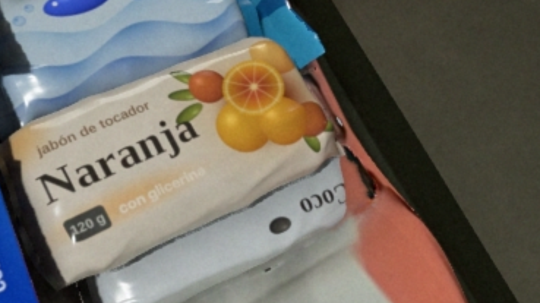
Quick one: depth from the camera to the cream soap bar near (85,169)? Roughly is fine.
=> 9in
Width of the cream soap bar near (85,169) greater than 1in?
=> Yes
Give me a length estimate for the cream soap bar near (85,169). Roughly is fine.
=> 4in
